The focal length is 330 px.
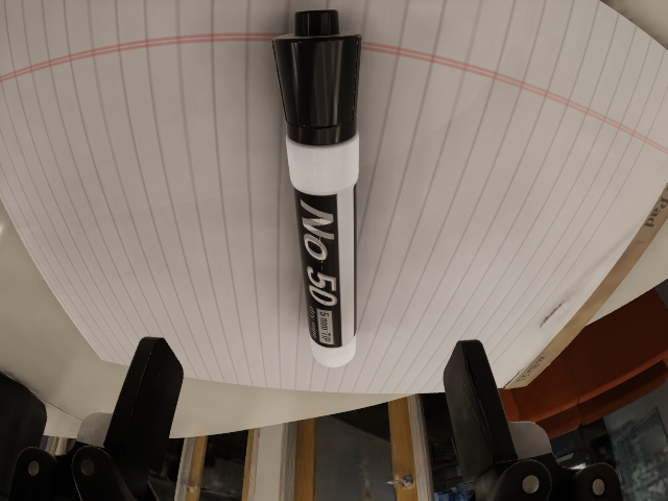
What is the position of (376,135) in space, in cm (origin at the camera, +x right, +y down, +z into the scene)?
(1.1, -3.0, 8.3)

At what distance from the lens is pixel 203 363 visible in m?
0.167

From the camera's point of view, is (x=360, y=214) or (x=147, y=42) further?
(x=360, y=214)

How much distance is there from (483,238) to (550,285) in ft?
0.170

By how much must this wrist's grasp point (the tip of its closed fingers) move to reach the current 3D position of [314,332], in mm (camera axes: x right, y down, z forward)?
(1, 4, 12)

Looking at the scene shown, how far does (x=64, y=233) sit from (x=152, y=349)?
0.070 meters

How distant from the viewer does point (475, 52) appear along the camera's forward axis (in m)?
0.066

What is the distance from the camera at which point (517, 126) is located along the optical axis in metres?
0.079

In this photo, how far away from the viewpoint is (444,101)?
0.076 metres

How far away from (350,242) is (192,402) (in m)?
0.220

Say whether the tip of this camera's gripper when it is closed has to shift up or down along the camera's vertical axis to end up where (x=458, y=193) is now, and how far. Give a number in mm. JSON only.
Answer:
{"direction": "up", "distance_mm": 42}

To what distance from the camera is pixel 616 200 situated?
3.71 inches

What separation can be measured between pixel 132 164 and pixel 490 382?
118mm

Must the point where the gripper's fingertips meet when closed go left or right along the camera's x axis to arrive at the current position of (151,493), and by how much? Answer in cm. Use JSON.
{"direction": "left", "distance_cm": 4.2}

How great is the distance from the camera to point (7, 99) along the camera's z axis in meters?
0.063

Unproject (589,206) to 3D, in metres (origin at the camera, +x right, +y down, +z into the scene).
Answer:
(0.093, -0.016, 0.096)

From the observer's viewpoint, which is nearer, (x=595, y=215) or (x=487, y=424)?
(x=487, y=424)

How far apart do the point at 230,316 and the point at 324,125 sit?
0.325 feet

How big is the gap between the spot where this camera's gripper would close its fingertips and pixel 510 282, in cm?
8.3

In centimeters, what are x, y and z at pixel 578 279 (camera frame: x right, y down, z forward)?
(11.2, 1.3, 12.4)

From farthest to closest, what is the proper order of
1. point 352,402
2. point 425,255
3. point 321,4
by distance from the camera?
point 352,402 > point 425,255 > point 321,4

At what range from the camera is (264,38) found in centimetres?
6.5

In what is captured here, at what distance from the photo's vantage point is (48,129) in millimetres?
73

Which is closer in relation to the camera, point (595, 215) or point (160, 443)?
point (160, 443)

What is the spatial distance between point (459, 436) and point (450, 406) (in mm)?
11

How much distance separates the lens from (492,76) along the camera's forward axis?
0.230ft

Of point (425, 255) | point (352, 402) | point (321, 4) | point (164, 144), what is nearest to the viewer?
point (321, 4)
